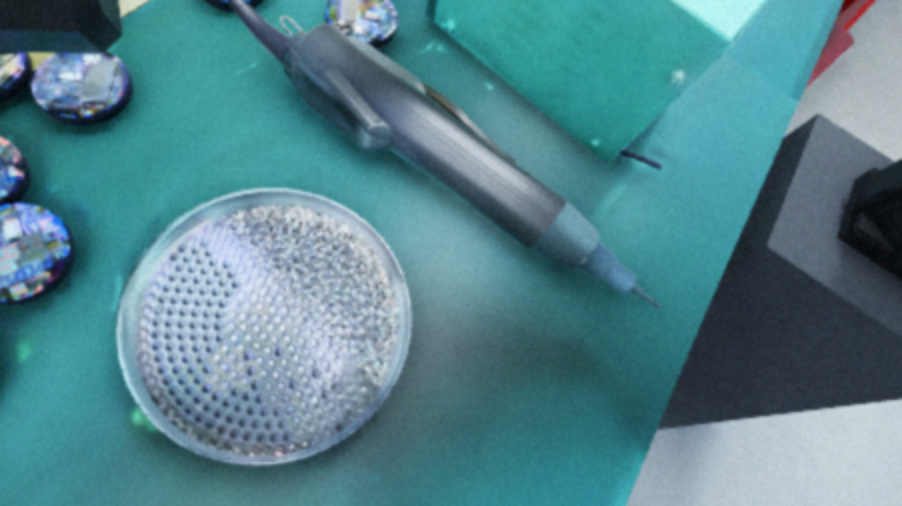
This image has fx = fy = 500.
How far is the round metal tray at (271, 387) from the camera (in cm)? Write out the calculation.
Physical span ≈ 12.3 cm
Edges: (160, 430), (367, 222)
Span in pixels = √((367 - 160)² + (430 - 222)²) = 293 px
Distance = focal length · physical span / span in pixels = 500 · 12.3 / 293 = 21.0 cm
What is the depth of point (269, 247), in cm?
23.3
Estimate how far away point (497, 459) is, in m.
0.223
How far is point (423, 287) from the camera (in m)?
0.250
